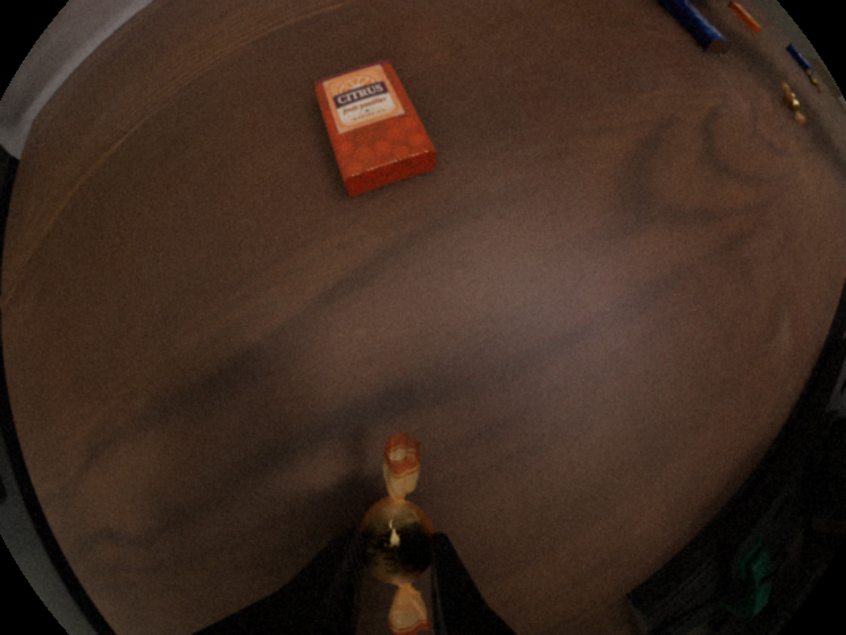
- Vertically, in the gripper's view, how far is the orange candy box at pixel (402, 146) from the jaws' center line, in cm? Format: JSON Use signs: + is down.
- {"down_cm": -11.9}
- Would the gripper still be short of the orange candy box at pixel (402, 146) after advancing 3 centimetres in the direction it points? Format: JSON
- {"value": true}
